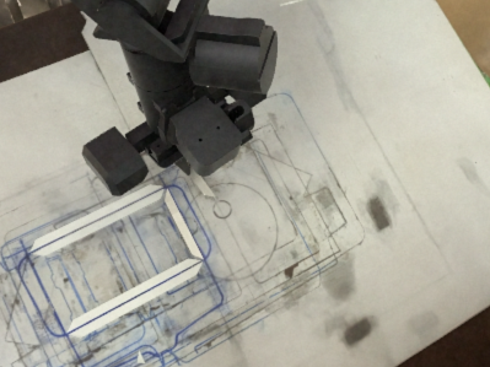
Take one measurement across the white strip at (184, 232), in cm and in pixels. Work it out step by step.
Real size ≈ 7.7 cm
Edge pixels: (165, 194), (197, 256)
Apparent size = √((197 - 165)² + (256 - 194)²) = 70 px
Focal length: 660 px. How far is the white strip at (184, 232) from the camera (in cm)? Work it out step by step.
Depth = focal length × real size / apparent size = 660 × 7.7 / 70 = 72.6 cm
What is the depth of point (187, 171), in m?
0.695
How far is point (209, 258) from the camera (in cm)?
72.8
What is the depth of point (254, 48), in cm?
52.0
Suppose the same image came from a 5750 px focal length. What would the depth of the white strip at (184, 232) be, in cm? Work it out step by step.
Depth = focal length × real size / apparent size = 5750 × 7.7 / 70 = 632.5 cm
